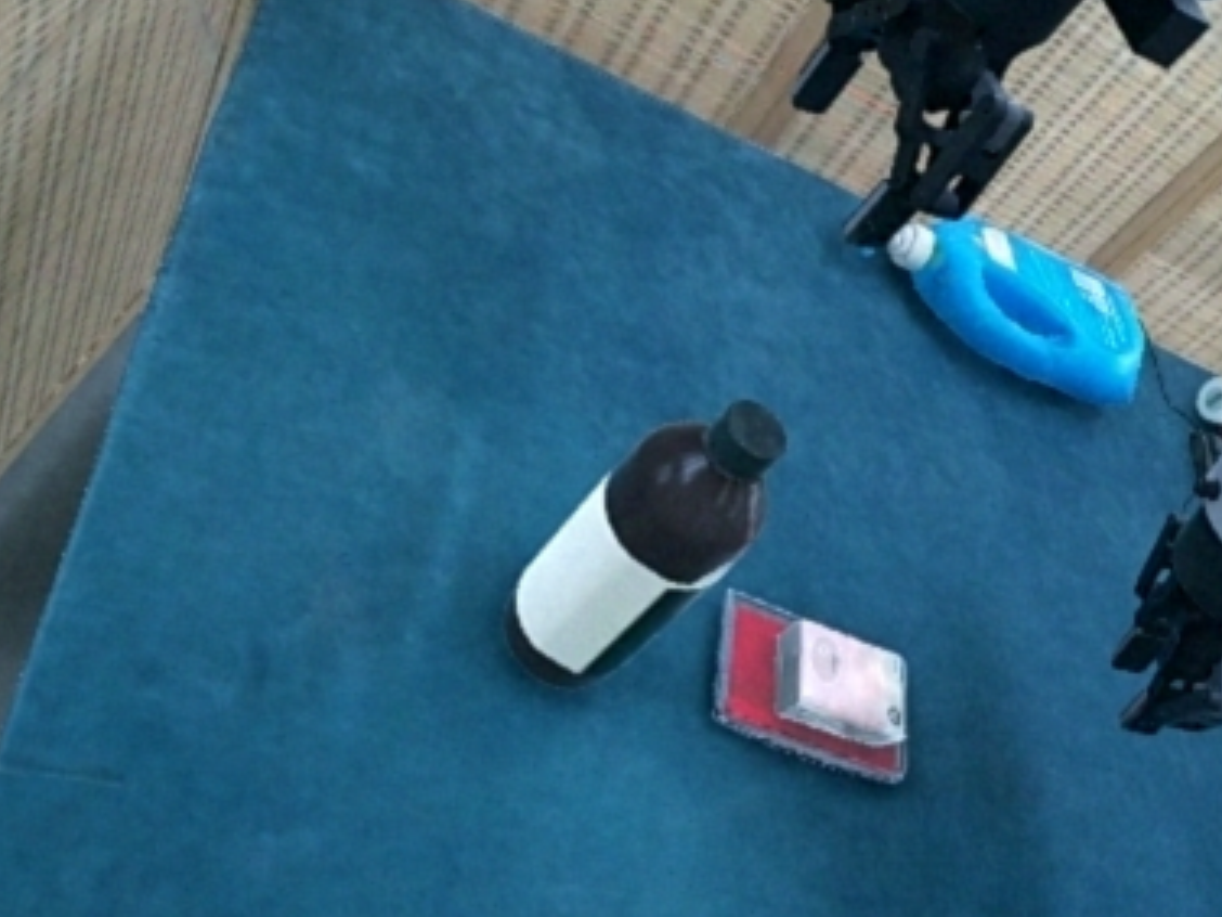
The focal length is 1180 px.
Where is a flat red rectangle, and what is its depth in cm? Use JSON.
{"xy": [755, 661], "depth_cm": 66.5}
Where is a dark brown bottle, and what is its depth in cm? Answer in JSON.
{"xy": [612, 541], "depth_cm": 50.8}
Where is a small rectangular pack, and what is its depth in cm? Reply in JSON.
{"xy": [823, 677], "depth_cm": 65.4}
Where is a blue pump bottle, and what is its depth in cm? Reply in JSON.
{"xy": [1067, 333], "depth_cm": 97.1}
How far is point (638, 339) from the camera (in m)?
0.769
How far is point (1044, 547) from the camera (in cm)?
90.0
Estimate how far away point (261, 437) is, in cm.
58.2
